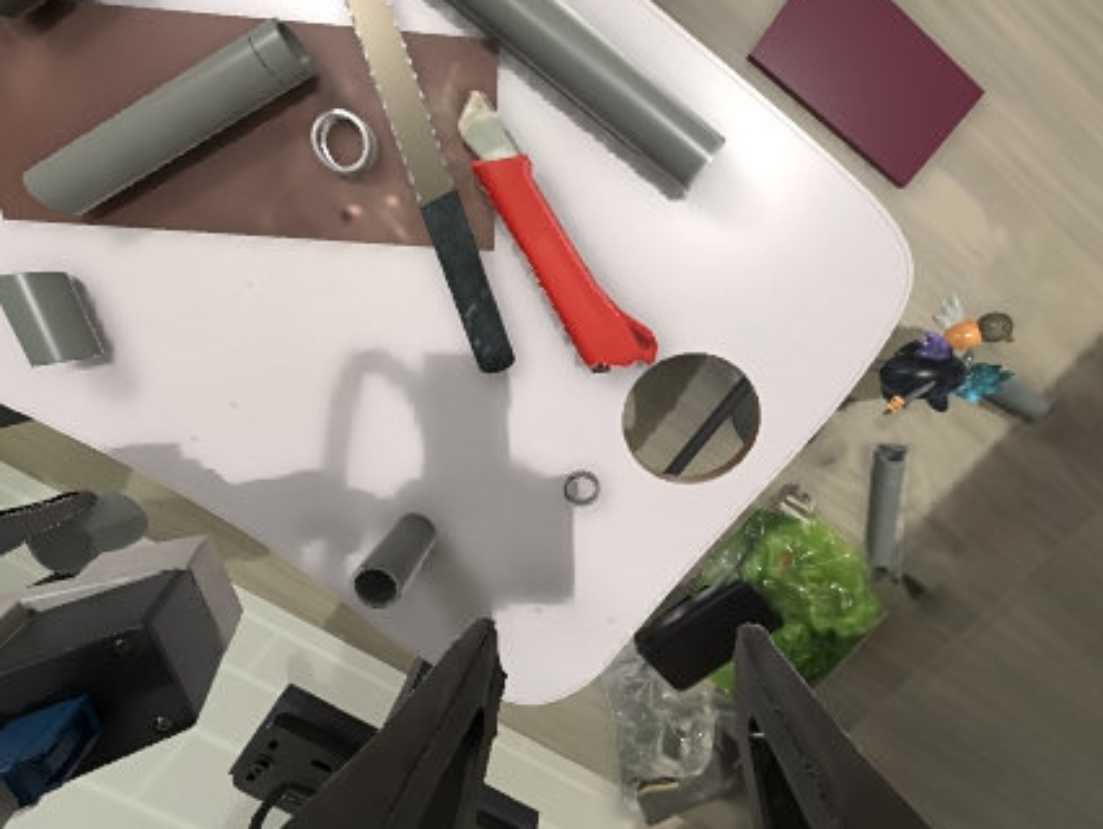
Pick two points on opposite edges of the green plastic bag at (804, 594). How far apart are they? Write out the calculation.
True size ≈ 20.9 cm
Endpoints: (730, 536), (864, 641)
Size in pixels = √((864 − 730)² + (641 − 536)²) = 170 px
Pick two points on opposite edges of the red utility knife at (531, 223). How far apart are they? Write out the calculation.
True size ≈ 13.8 cm
Endpoints: (458, 119), (629, 364)
Size in pixels = √((629 − 458)² + (364 − 119)²) = 299 px
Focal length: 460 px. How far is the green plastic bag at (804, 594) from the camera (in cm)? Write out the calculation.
Depth = focal length × true size / size in pixels = 460 × 20.9 / 170 = 56.6 cm
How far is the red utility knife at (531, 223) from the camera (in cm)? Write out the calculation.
Depth = focal length × true size / size in pixels = 460 × 13.8 / 299 = 21.2 cm
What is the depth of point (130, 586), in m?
0.112
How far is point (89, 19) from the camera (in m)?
0.208
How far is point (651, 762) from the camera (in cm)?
59.2
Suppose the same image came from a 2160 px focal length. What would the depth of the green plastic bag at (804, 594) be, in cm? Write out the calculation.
Depth = focal length × true size / size in pixels = 2160 × 20.9 / 170 = 265.6 cm
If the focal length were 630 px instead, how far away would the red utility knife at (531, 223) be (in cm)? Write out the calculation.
Depth = focal length × true size / size in pixels = 630 × 13.8 / 299 = 29.1 cm
